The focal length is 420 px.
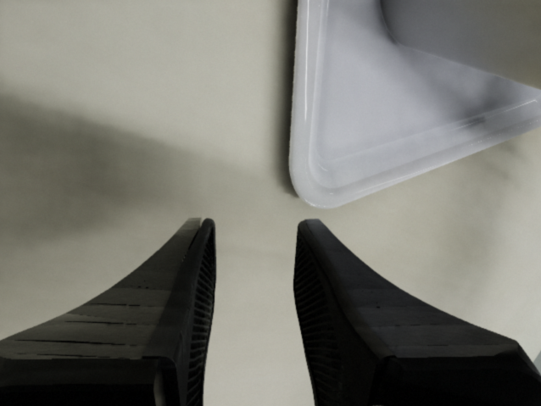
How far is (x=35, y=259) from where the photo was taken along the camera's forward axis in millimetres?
130

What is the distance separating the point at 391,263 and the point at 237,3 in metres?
0.20

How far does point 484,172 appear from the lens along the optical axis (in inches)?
11.94

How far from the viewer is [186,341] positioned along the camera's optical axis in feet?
0.21

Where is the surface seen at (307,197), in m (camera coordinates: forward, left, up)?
(0.178, -0.016, 0.002)

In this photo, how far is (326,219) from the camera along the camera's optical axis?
8.36 inches

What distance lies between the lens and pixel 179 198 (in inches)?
6.03

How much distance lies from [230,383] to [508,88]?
0.797 feet

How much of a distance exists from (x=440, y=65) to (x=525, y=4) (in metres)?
0.09

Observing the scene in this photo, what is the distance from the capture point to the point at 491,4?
5.04 inches

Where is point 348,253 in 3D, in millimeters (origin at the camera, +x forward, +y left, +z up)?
(96, -18, -11)

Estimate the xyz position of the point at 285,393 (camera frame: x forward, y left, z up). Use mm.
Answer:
(264, -9, -120)

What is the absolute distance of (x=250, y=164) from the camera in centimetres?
16.7

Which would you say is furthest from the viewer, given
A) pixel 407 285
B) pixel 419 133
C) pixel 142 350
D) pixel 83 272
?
pixel 407 285

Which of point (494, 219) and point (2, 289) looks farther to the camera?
point (494, 219)

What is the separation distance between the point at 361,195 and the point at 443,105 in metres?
0.07

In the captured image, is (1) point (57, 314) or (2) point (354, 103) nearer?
(1) point (57, 314)

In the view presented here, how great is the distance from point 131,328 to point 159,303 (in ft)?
0.04

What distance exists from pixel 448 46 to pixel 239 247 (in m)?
0.11

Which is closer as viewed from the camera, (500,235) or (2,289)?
(2,289)

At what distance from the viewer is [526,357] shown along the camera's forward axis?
0.183 feet

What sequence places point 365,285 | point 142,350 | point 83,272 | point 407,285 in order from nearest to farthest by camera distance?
point 142,350 → point 365,285 → point 83,272 → point 407,285

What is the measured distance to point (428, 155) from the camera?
0.23 metres
